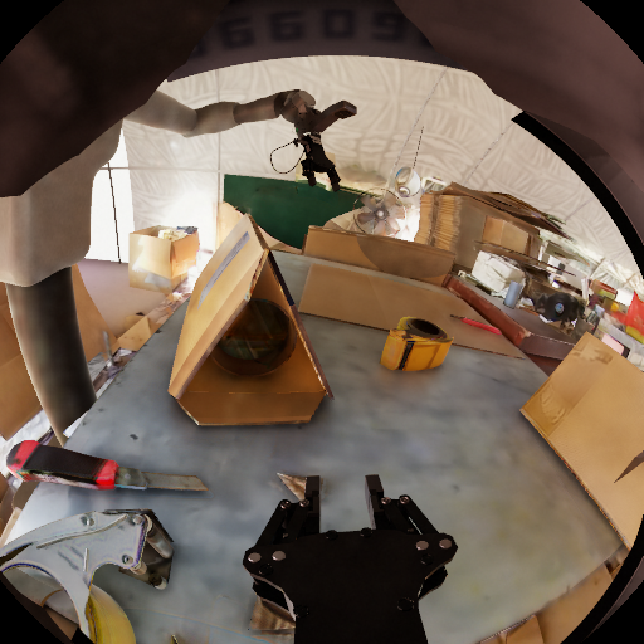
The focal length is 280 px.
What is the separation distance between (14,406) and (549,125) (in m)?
1.640

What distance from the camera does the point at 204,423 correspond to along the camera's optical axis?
0.285 meters

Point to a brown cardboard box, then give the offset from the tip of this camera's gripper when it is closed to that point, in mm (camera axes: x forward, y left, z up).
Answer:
[224, 346], offset (226, 150, 67)

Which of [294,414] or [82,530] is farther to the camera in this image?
[294,414]

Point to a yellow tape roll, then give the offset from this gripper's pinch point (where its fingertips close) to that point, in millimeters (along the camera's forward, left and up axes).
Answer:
(411, 342), offset (313, -141, 66)

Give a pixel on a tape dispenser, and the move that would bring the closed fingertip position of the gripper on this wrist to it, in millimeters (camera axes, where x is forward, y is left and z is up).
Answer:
[150, 565], offset (-28, 142, -82)

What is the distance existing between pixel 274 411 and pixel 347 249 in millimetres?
934

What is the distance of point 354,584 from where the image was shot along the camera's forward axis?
0.241ft

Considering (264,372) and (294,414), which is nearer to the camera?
(294,414)

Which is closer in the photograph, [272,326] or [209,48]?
[209,48]

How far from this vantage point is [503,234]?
1.085 metres

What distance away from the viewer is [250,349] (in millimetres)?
396

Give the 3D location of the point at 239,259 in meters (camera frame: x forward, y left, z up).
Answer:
(0.337, 0.102, 0.077)

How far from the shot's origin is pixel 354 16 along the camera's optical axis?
9 mm

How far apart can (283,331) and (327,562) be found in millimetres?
333

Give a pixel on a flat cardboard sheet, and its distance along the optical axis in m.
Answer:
[374,308], 0.740 m

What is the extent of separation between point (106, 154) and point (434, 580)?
58.2cm

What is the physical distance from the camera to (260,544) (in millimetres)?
98

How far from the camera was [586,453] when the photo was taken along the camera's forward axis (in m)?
0.276

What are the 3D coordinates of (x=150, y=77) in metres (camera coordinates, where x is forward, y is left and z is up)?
(0.009, 0.009, 0.013)

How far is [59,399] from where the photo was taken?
339mm
